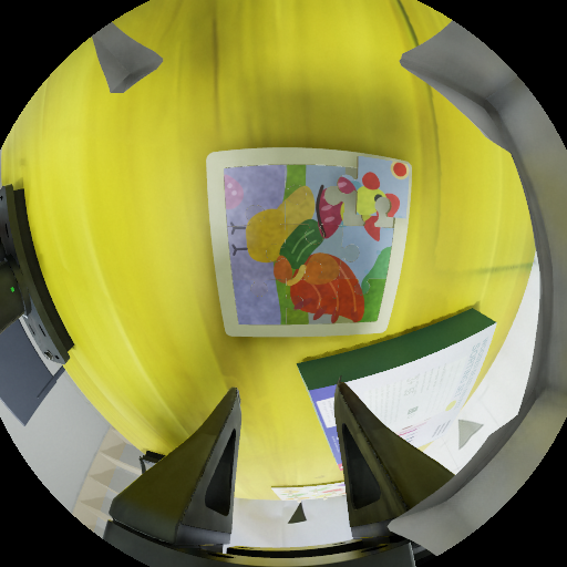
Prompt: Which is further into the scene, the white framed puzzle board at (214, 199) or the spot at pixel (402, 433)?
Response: The spot at pixel (402, 433).

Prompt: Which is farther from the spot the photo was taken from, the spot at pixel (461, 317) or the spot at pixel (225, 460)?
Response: The spot at pixel (461, 317).

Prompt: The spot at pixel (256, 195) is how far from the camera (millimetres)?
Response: ~99 millimeters.

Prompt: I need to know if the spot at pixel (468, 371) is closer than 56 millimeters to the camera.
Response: No.

